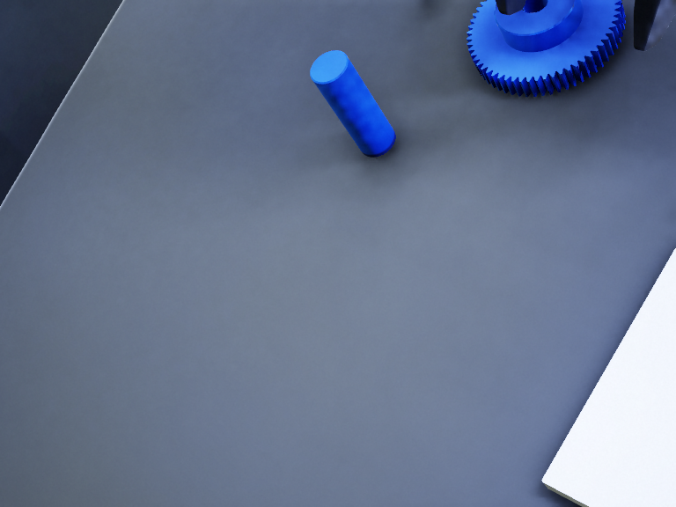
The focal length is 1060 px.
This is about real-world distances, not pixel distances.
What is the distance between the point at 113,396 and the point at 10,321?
7.9 centimetres

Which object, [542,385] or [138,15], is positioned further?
[138,15]

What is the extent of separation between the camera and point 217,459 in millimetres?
394

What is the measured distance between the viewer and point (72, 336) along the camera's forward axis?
458 millimetres

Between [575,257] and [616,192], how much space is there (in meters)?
0.029

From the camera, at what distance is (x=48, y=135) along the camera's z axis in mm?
536

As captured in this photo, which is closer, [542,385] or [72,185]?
[542,385]

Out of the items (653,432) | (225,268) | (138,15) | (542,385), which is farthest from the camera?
(138,15)

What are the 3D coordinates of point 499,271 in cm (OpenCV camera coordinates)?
(5.9, 0.7, 38.4)

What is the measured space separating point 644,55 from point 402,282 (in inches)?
5.03

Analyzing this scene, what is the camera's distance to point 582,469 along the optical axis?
32.7 centimetres

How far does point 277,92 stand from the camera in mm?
482

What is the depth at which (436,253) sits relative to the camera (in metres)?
0.400

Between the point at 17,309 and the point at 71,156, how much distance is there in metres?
0.084

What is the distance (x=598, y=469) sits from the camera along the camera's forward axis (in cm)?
32.5

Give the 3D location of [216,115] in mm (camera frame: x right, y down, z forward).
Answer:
(-56, -64, 492)

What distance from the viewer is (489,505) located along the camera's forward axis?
0.340 m
